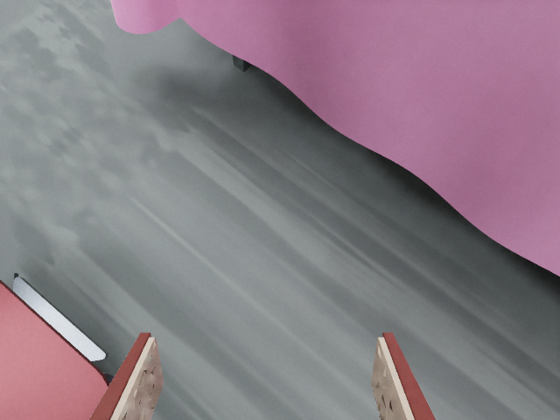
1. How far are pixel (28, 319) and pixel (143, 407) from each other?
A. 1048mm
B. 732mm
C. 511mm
C.
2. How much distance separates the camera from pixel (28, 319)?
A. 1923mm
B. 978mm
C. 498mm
C.
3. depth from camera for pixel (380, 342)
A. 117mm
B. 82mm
A.
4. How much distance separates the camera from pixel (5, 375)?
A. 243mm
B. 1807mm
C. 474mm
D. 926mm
C.
